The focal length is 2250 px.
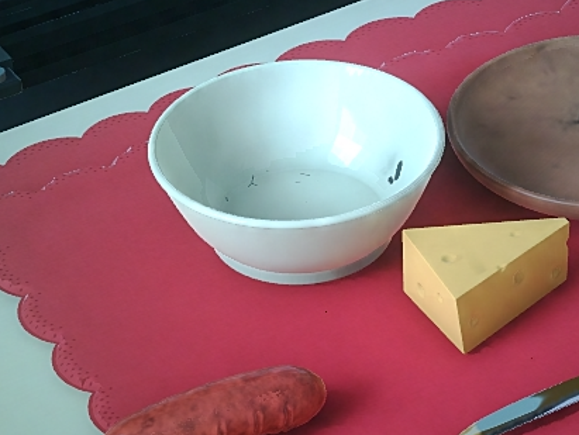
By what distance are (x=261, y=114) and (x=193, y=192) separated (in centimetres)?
5.5

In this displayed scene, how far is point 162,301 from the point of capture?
3.205 ft

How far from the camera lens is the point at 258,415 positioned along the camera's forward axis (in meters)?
0.88

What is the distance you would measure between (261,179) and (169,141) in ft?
0.18

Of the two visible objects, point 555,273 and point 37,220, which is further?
point 37,220

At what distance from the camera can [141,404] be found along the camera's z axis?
0.92m

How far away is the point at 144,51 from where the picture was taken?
1579 millimetres

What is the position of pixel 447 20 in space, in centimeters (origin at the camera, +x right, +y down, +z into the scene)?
(8.1, -10.2, 116.0)

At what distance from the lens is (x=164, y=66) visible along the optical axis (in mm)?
1561

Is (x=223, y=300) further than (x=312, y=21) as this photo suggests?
No

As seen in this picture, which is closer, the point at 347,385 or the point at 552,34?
the point at 347,385

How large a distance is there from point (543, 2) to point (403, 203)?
0.26 meters

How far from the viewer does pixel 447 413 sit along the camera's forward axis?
0.91 meters

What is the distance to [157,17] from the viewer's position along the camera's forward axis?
124.3 centimetres

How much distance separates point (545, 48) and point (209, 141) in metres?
0.19

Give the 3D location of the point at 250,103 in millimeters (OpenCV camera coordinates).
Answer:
(-18, -52, 1034)

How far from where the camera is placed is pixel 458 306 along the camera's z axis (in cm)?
91.8

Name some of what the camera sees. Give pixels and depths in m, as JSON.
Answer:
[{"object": "silver knife", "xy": [506, 415], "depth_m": 0.898}, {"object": "bowl", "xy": [288, 186], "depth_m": 1.028}, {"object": "yellow cheese wedge", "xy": [516, 265], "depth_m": 0.937}, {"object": "red sausage", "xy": [148, 430], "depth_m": 0.867}, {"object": "brown wooden plate", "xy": [554, 111], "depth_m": 1.067}]
